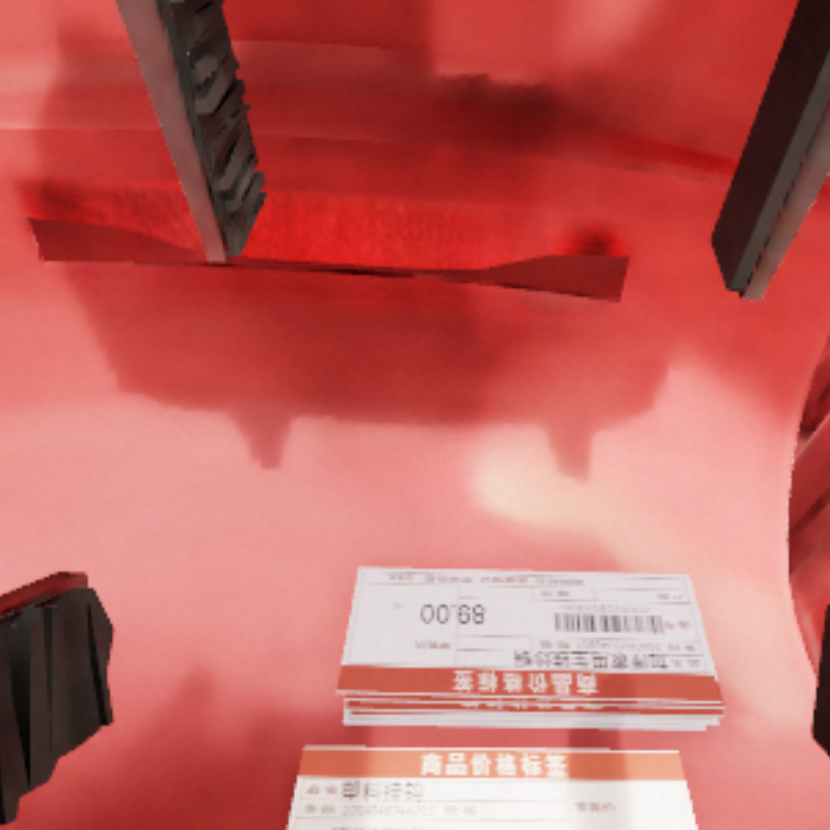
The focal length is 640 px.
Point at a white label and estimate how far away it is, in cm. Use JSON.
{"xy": [592, 638], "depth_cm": 16.6}
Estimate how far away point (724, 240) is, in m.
0.128
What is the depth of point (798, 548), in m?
0.393
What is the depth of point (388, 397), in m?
0.233
